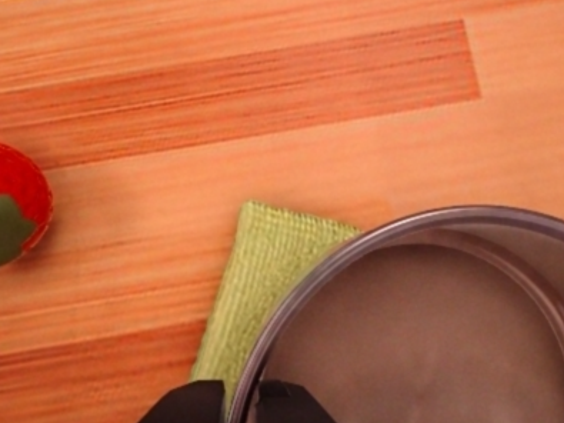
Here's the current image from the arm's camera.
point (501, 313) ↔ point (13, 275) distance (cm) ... 15
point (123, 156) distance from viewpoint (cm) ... 14
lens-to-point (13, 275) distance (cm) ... 14
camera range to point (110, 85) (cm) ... 14
